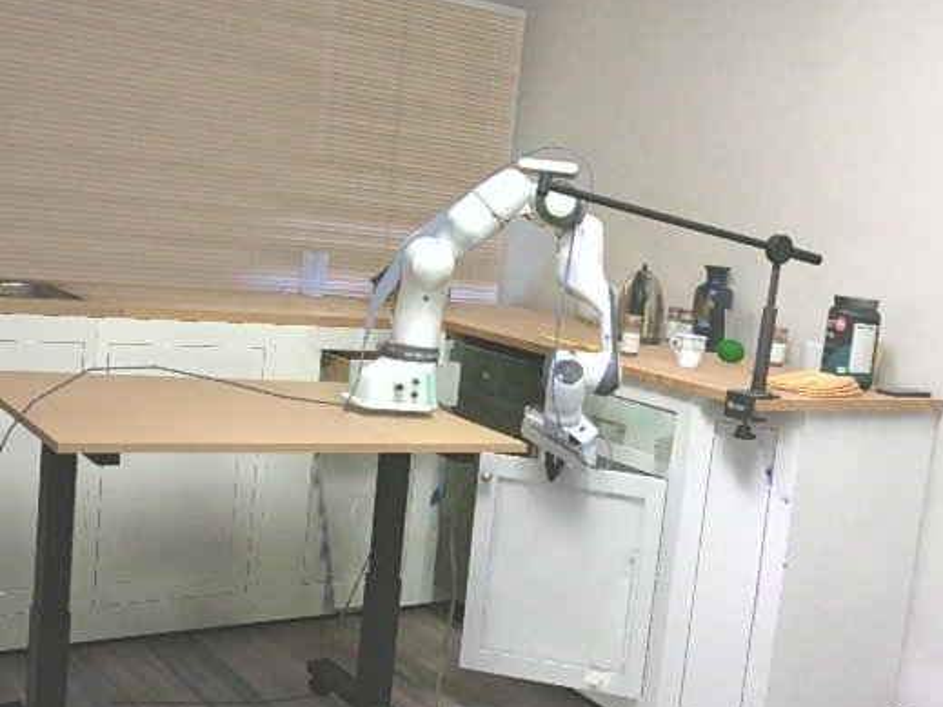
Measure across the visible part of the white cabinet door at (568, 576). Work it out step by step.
Physical size ≈ 47.0 cm
Edges: (469, 564), (653, 587)
Size in the image = √((653 - 469)² + (587 - 564)²) = 185 px
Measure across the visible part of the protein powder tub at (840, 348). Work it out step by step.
Physical size ≈ 13.4 cm
Edges: (823, 344), (877, 351)
Size in the image = √((877 - 823)² + (351 - 344)²) = 54 px
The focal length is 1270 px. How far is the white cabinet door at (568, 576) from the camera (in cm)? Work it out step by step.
Depth = focal length × physical size / size in the image = 1270 × 47.0 / 185 = 322.6 cm
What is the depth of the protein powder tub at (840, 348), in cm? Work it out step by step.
Depth = focal length × physical size / size in the image = 1270 × 13.4 / 54 = 315.1 cm
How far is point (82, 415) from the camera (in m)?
2.412
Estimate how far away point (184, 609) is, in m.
3.513
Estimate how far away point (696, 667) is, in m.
3.074
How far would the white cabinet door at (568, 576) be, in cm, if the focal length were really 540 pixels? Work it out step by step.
Depth = focal length × physical size / size in the image = 540 × 47.0 / 185 = 137.2 cm
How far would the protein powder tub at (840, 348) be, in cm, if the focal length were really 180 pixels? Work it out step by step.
Depth = focal length × physical size / size in the image = 180 × 13.4 / 54 = 44.7 cm
